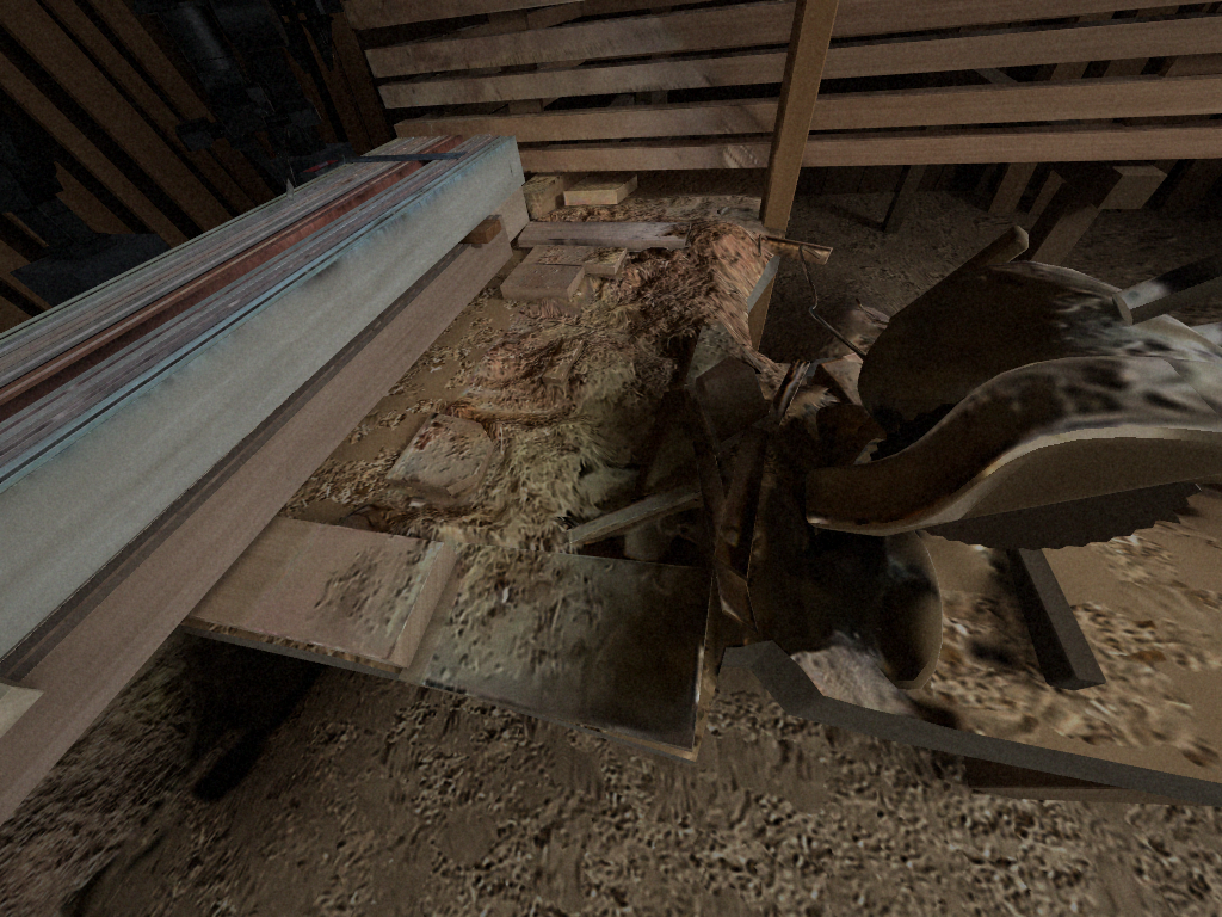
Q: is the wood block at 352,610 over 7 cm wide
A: yes
